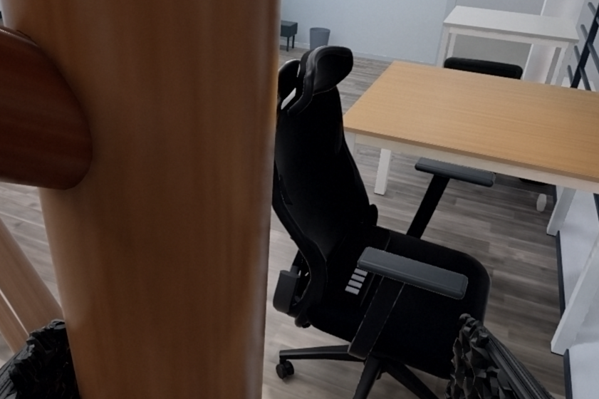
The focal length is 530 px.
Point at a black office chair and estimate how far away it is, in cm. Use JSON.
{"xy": [372, 271], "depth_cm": 121.1}
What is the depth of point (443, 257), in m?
1.69
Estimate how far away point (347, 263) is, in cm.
157.2
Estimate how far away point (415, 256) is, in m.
1.69
